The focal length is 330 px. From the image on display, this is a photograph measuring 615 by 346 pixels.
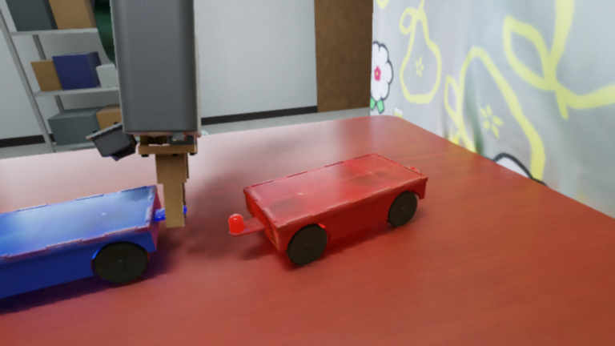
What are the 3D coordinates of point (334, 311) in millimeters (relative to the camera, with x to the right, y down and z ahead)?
(18, 92, 218)

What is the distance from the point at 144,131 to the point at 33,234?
0.123m

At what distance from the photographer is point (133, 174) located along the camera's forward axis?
442mm

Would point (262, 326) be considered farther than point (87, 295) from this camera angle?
No

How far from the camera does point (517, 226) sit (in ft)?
0.971

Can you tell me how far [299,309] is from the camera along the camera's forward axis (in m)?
0.220

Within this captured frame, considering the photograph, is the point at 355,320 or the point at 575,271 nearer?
the point at 355,320

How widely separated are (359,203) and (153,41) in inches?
7.19

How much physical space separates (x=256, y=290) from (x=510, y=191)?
29.0 centimetres

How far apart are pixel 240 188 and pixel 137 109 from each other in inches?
7.85

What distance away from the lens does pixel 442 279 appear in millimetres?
240

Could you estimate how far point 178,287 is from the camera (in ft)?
0.800

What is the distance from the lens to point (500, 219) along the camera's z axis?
30.8 cm

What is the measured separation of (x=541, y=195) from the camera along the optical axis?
343mm

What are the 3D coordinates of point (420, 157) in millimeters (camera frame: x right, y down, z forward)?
(156, -21, 452)

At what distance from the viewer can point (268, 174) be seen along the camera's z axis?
0.423 m

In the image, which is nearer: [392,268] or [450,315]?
[450,315]

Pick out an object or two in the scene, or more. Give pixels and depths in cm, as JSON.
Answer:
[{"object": "red carriage", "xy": [385, 195], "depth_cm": 27.5}, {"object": "blue carriage", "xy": [40, 235], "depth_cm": 23.3}]
